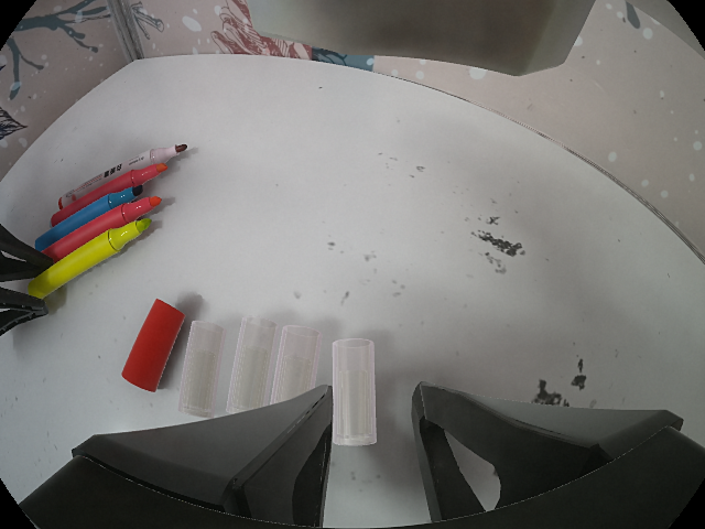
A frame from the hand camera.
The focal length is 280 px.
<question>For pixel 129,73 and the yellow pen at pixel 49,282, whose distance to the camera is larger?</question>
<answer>The farther one is pixel 129,73.</answer>
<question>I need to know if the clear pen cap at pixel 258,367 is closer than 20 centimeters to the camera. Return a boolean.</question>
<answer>True</answer>
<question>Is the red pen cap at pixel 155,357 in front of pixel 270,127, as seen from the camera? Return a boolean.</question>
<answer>True</answer>
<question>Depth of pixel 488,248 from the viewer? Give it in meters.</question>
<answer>Roughly 0.130 meters.</answer>
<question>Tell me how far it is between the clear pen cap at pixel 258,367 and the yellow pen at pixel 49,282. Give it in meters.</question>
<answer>They're about 0.166 meters apart.</answer>
